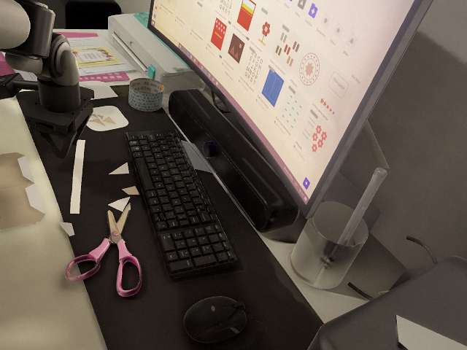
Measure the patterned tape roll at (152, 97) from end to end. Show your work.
Actual size ≈ 7.4 cm
Opposite edges: (129, 93), (163, 95)
Size in the image = √((163 − 129)² + (95 − 93)²) = 34 px
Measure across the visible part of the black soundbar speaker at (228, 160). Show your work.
Actual size ≈ 8.8 cm
Opposite edges: (214, 171), (250, 144)
Size in the image = √((250 − 214)² + (171 − 144)²) = 45 px
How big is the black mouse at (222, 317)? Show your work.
Actual size ≈ 8.2 cm
Opposite edges: (183, 323), (245, 315)
Size in the image = √((245 − 183)² + (323 − 315)²) = 63 px
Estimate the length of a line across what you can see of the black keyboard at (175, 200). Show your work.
Actual size ≈ 10.4 cm
Opposite edges: (147, 209), (204, 192)
Size in the image = √((204 − 147)² + (209 − 192)²) = 59 px
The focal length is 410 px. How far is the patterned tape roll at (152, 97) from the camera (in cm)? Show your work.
Depth = focal length × actual size / size in the image = 410 × 7.4 / 34 = 89.2 cm
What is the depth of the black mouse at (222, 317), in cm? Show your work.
Depth = focal length × actual size / size in the image = 410 × 8.2 / 63 = 53.4 cm
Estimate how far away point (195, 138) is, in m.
0.839
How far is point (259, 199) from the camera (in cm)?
67.1
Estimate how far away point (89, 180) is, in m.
0.699
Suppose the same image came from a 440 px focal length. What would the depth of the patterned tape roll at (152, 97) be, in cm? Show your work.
Depth = focal length × actual size / size in the image = 440 × 7.4 / 34 = 95.8 cm
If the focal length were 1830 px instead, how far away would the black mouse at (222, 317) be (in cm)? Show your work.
Depth = focal length × actual size / size in the image = 1830 × 8.2 / 63 = 238.2 cm
